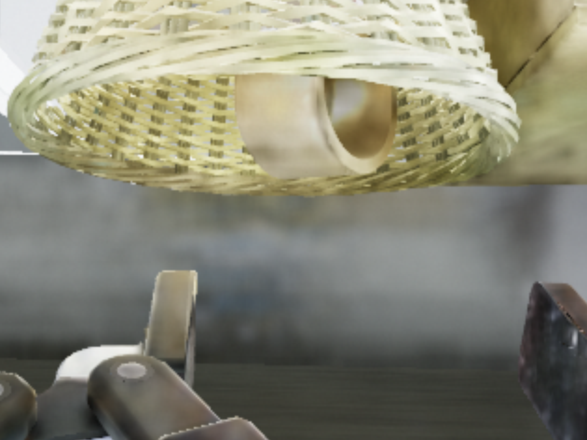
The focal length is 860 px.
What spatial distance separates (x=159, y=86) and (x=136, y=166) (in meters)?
0.040

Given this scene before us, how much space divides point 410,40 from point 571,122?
123 millimetres

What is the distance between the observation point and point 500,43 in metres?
0.296

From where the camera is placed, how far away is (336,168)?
0.328 metres

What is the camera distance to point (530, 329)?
16.6 centimetres

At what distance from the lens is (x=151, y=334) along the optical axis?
13.2cm

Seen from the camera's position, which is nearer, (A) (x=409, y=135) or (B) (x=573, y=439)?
(B) (x=573, y=439)

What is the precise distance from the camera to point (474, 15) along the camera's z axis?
12.64 inches

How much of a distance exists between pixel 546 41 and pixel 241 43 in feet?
0.356

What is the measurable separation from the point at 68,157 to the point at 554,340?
0.792 ft

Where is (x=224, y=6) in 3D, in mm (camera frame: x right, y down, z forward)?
(-16, -51, 205)

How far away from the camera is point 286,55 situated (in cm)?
19.5

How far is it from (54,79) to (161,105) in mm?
178

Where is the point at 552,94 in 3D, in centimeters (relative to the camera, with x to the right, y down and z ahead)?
(8.5, -4.1, 28.7)

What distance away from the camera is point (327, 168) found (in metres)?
0.330

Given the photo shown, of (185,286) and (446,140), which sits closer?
(185,286)

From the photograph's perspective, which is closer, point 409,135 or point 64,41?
point 64,41

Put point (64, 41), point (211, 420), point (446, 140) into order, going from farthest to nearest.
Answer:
point (446, 140) > point (64, 41) > point (211, 420)

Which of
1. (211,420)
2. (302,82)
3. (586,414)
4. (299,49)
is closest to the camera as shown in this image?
(211,420)

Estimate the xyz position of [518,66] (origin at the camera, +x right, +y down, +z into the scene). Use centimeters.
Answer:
(7.2, -4.9, 28.0)

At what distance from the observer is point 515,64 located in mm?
283

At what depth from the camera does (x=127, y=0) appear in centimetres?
21.8

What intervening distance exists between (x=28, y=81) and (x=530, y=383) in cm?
15.4
